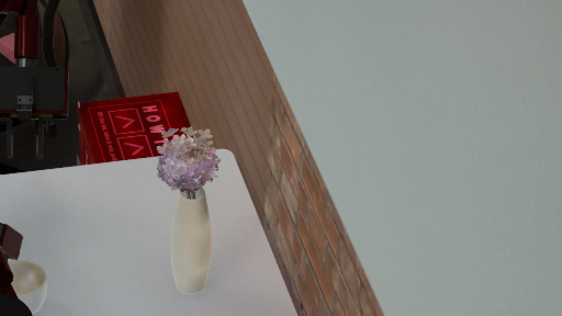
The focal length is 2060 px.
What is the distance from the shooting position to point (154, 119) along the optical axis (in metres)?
4.574

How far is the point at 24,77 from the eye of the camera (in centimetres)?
363.1

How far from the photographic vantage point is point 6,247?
11.471 ft

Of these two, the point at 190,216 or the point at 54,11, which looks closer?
the point at 190,216

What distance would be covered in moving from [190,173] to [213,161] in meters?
0.046

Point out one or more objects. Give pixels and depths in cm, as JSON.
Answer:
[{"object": "tall white vase", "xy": [194, 223], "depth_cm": 363.9}]

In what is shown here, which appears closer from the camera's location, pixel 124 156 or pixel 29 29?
pixel 29 29

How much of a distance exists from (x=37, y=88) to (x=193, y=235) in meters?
0.379

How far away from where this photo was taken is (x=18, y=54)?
11.948ft

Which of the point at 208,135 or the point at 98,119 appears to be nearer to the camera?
the point at 208,135

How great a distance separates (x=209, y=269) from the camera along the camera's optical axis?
3.731m

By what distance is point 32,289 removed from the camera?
371.4 cm

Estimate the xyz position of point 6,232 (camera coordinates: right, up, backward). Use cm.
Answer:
(-46.6, -12.6, -348.7)

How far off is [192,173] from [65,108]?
0.265 meters

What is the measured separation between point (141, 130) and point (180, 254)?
901 millimetres

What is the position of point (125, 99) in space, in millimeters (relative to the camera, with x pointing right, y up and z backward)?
(-350, 132, -4632)

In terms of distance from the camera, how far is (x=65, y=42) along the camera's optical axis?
196.69 inches

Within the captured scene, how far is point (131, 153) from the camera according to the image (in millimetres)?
4467
